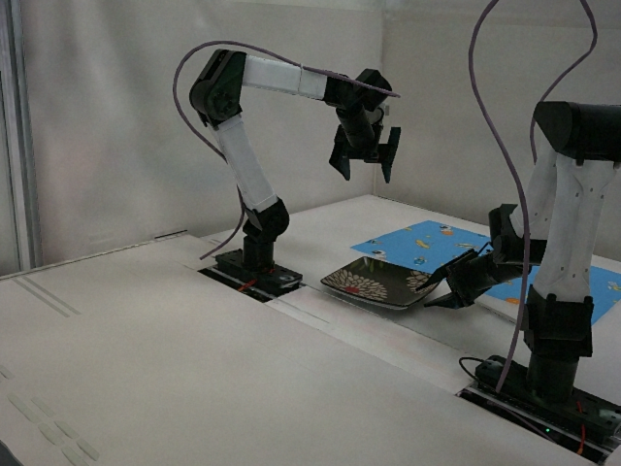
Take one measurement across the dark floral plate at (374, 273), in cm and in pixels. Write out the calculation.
Actual size ≈ 19.9 cm
Opposite edges: (334, 270), (427, 295)
Apparent size = √((427 − 334)² + (295 − 270)²) = 96 px
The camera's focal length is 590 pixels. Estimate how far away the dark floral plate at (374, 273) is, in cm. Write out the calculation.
Distance = focal length × actual size ÷ apparent size = 590 × 19.9 ÷ 96 = 122.3 cm
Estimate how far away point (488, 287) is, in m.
1.099
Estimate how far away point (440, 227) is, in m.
1.638
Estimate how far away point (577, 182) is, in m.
0.754
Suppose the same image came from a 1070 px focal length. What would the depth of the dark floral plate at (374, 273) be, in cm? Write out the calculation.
Distance = focal length × actual size ÷ apparent size = 1070 × 19.9 ÷ 96 = 221.8 cm
